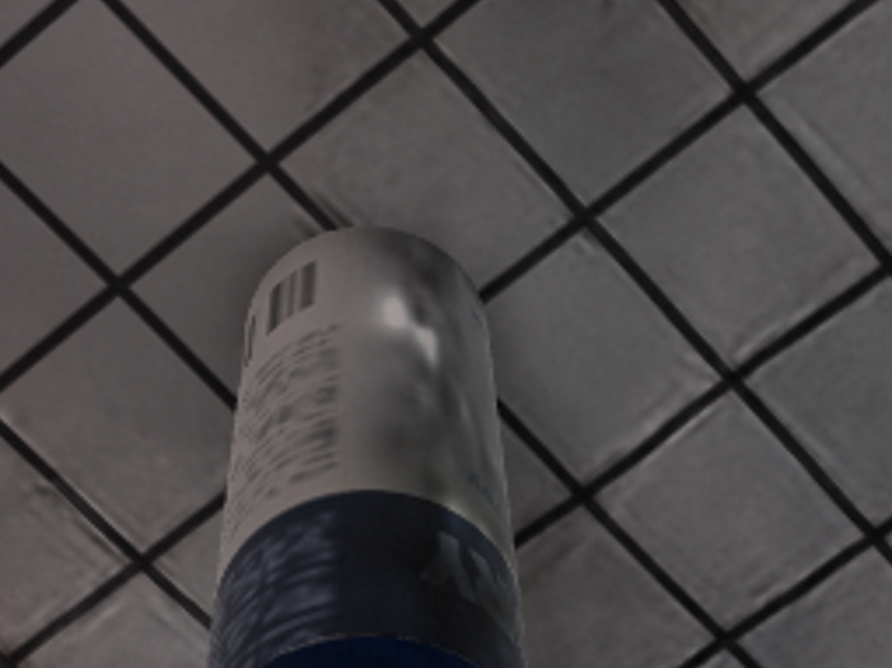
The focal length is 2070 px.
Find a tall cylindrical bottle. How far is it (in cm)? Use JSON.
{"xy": [334, 491], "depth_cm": 30.2}
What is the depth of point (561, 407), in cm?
40.5
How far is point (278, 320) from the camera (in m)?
0.365
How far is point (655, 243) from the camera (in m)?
0.393
